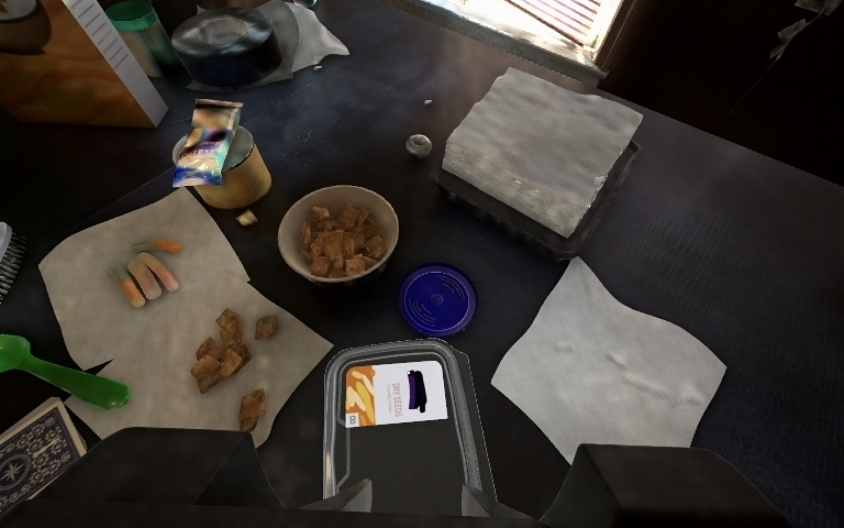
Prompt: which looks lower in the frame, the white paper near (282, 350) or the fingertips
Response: the fingertips

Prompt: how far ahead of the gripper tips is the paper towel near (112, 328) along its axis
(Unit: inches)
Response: 7.1 in

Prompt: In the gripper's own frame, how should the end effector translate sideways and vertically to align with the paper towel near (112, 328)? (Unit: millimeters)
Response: 303 mm to the left / 24 mm down

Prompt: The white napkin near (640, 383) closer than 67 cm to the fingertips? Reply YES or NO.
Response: YES

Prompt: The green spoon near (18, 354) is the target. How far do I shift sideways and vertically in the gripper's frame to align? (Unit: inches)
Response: 14.8 in to the left / 1.6 in down

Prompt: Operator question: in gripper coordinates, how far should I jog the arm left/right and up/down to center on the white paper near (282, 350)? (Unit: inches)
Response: 5.3 in to the left / 1.7 in down

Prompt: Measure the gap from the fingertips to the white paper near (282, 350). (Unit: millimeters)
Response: 225 mm

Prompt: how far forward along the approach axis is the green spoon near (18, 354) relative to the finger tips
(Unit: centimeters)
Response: 15.9 cm

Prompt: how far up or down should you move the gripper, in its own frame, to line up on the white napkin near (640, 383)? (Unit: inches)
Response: 2.8 in down

